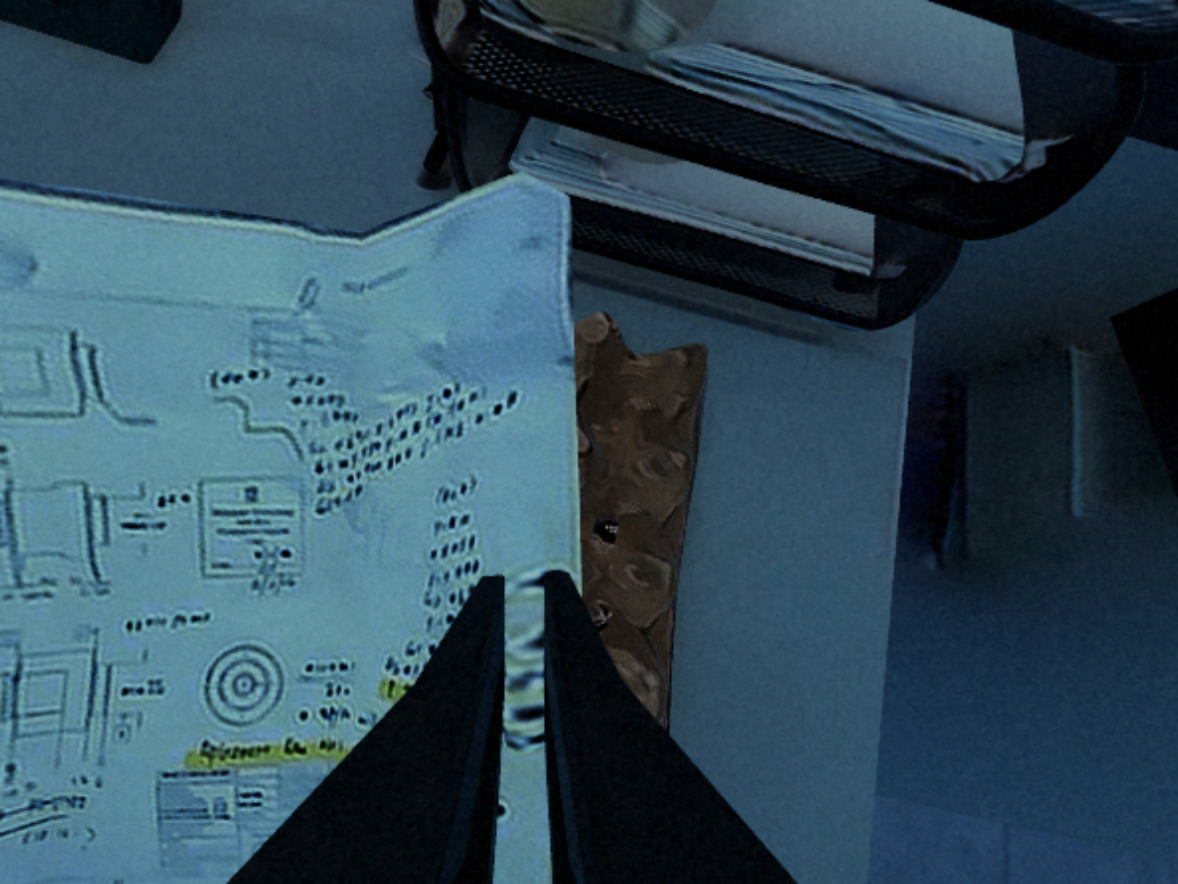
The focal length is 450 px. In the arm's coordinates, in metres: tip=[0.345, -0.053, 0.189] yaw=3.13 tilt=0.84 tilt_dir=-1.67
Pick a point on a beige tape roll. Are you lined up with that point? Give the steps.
Beige tape roll: pixel (573, 8)
Going straight down, the gripper lands at: (504, 590)
Offset right in the picture: about 0.019 m
Offset up in the picture: about 0.199 m
Picture right, in the arm's axes = (cos(yaw), sin(yaw)) = (cos(3.13), sin(3.13)) = (-1.000, 0.012)
Picture up, in the arm's axes = (-sin(yaw), cos(yaw)) = (-0.012, -1.000)
Move = offset right * picture right + offset up * picture up = 0.019 * (-1.000, 0.012) + 0.199 * (-0.012, -1.000) = (-0.021, -0.199) m
Goal = tip + move = (0.345, -0.053) + (-0.021, -0.199) = (0.324, -0.252) m
Distance to move = sqrt((-0.021)^2 + (-0.199)^2) = 0.200 m
Lined up (within 0.02 m)? 0.200 >= 0.02, so no
